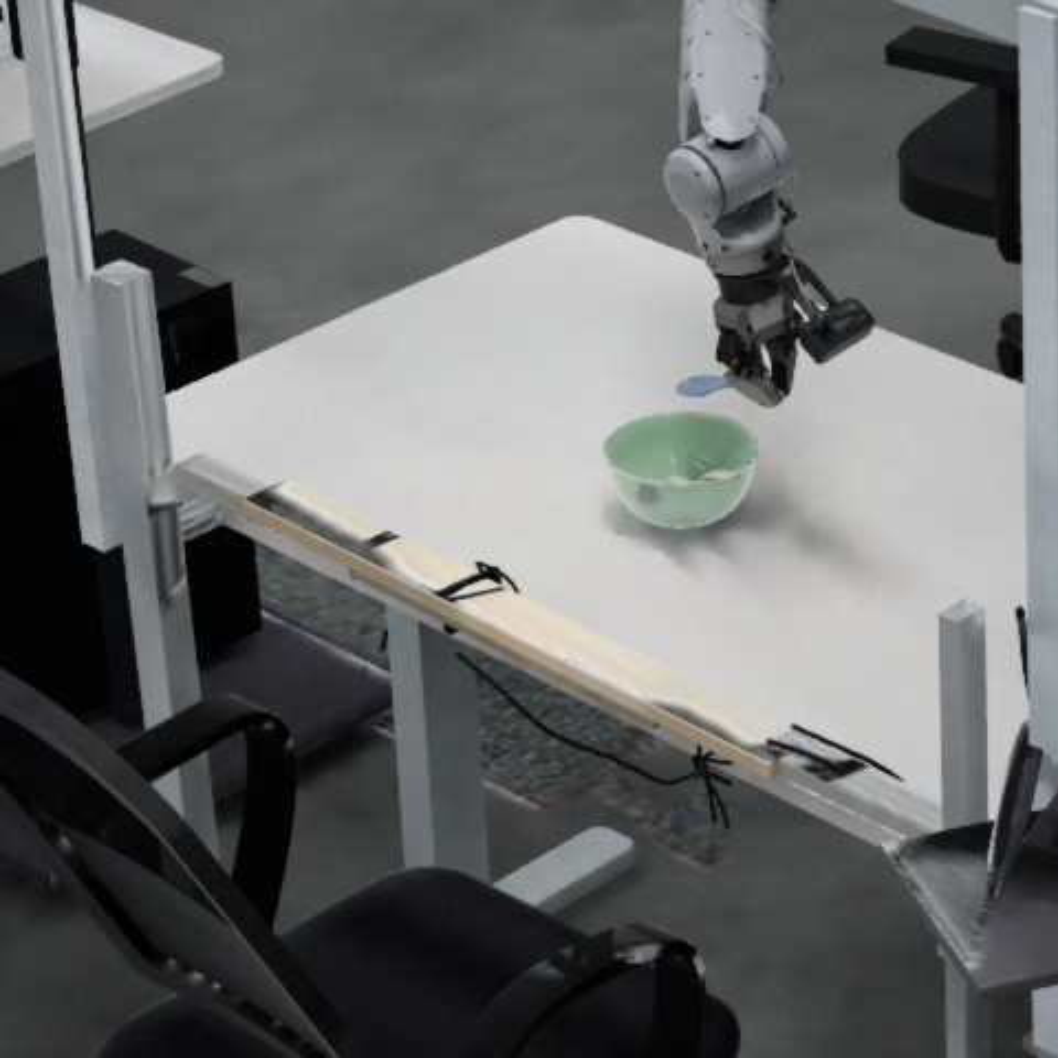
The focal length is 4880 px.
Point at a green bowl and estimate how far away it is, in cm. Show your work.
Location: (627, 455)
Opposite edges: (608, 470), (753, 470)
Apparent size = 753 − 608 = 145 px
True size ≈ 13.9 cm
Depth = focal length × true size / apparent size = 4880 × 13.9 / 145 = 467.8 cm
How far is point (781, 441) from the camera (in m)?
4.877
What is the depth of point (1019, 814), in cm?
371.1
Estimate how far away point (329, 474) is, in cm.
484.7
